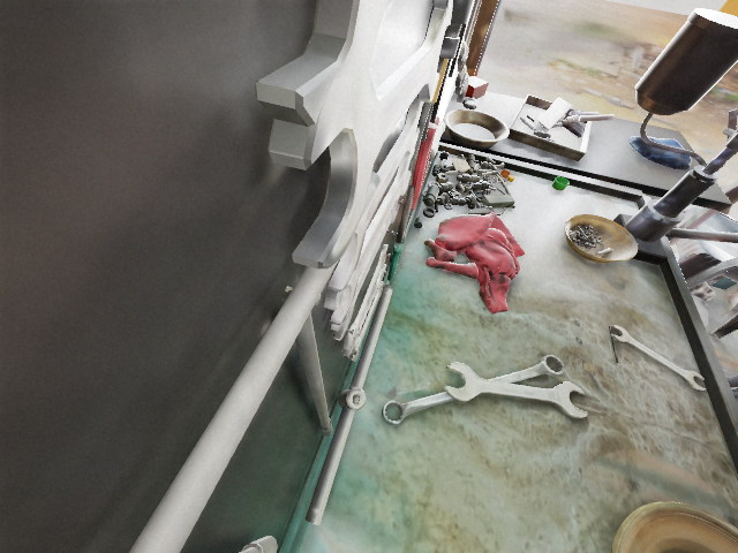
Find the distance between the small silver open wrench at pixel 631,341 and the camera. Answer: 55.5 centimetres
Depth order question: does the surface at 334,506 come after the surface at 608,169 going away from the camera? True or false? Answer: false
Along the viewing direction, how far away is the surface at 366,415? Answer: 44.3 centimetres
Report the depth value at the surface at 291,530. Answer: 34.4 centimetres
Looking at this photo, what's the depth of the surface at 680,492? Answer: 41.9 centimetres
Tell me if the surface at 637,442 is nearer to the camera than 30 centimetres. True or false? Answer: false
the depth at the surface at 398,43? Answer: 15.2 centimetres
